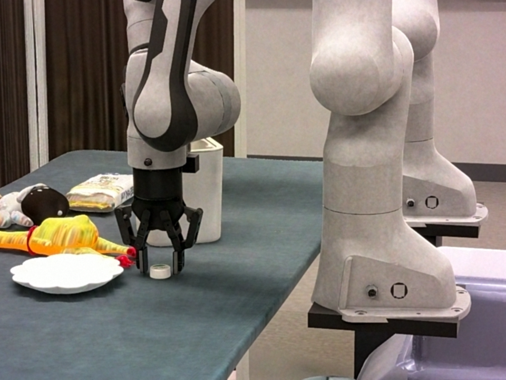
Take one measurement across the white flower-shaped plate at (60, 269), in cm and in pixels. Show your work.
Actual span ≈ 16.4 cm
Edge pixels: (11, 273), (120, 273)
Span in the image = 120 - 11 = 109 px
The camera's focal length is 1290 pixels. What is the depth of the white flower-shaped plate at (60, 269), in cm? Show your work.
Distance = focal length · actual span / span in the image = 1290 · 16.4 / 109 = 194.1 cm
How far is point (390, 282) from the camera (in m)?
1.753
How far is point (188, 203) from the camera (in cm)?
214.2
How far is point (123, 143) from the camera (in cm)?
309.0
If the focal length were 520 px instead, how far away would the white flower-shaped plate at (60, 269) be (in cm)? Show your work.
Distance = focal length · actual span / span in the image = 520 · 16.4 / 109 = 78.2 cm
